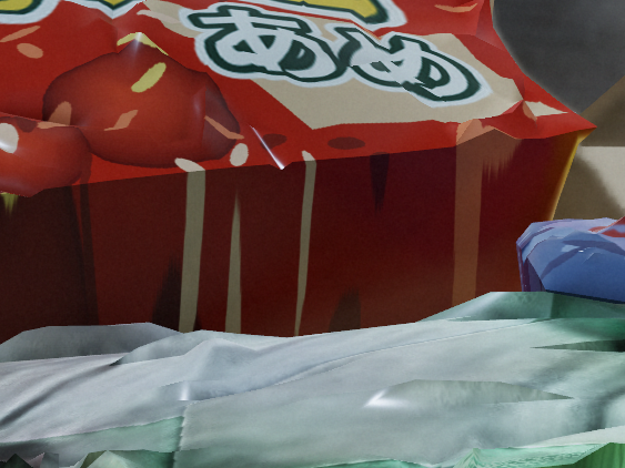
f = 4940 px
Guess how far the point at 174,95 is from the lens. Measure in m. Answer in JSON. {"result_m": 0.605}
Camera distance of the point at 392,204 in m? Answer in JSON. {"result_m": 0.607}
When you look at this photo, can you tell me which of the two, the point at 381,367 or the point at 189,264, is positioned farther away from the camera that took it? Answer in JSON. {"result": "point at 189,264"}
